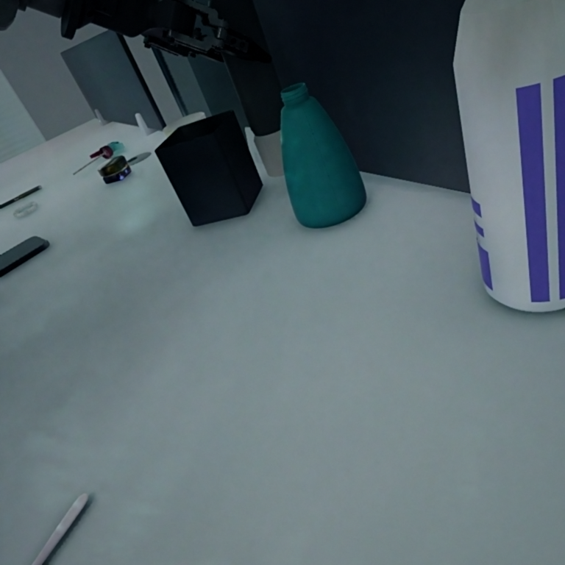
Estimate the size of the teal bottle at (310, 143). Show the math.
Real size ≈ 14.6 cm
Endpoints: (291, 86), (337, 224)
Size in pixels = √((337 − 291)² + (224 − 86)²) = 145 px
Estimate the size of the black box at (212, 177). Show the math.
Real size ≈ 14.5 cm
Endpoints: (190, 122), (229, 219)
Size in pixels = √((229 − 190)² + (219 − 122)²) = 105 px
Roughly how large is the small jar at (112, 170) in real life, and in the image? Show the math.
Real size ≈ 5.8 cm
Endpoints: (102, 176), (128, 163)
Size in pixels = √((128 − 102)² + (176 − 163)²) = 29 px
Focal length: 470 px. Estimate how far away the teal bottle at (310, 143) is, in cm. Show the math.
Distance = focal length × real size / size in pixels = 470 × 14.6 / 145 = 47.3 cm
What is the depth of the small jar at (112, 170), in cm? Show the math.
Distance = focal length × real size / size in pixels = 470 × 5.8 / 29 = 94.0 cm
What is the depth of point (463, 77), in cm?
24.9
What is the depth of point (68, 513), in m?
0.30
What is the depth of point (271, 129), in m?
0.55
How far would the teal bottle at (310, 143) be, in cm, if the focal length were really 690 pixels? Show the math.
Distance = focal length × real size / size in pixels = 690 × 14.6 / 145 = 69.5 cm
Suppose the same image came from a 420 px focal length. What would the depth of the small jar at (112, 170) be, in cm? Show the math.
Distance = focal length × real size / size in pixels = 420 × 5.8 / 29 = 84.0 cm
